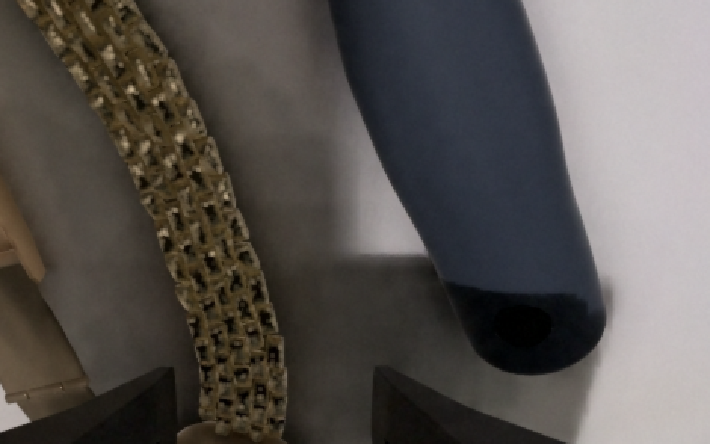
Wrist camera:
| closer: the blue handled screwdriver located at x=426, y=38 or the point at x=647, y=135 | blue handled screwdriver located at x=426, y=38 |
| the point at x=233, y=265 camera range (cm) | 11 |
| larger camera distance the point at x=455, y=64 or the point at x=41, y=118 | point at x=41, y=118 |
| depth reading for the small gold watch located at x=100, y=41 (cm) | 9 |
